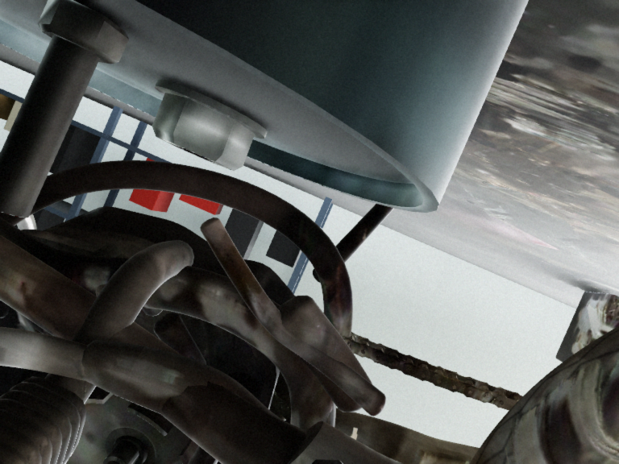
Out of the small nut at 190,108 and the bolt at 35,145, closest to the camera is the bolt.
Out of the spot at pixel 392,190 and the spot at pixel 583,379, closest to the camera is the spot at pixel 392,190.
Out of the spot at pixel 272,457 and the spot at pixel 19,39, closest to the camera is the spot at pixel 19,39.
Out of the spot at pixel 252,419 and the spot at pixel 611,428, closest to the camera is the spot at pixel 252,419.
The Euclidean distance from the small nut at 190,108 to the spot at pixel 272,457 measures 0.19 m.
